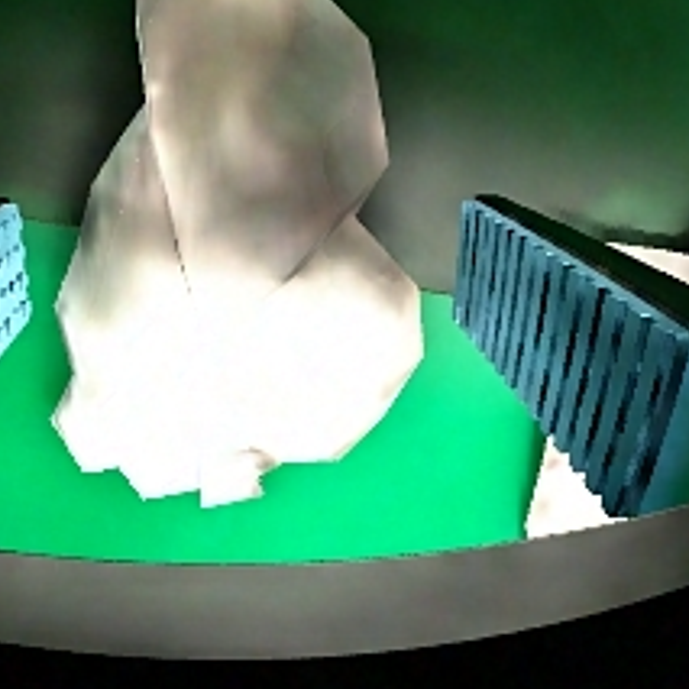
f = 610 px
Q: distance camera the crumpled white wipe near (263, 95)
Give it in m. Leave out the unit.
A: 0.090
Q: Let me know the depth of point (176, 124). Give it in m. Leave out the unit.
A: 0.087
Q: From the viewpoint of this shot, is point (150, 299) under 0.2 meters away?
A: yes
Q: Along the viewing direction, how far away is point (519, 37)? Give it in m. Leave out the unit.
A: 0.119
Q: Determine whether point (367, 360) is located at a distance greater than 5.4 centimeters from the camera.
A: yes
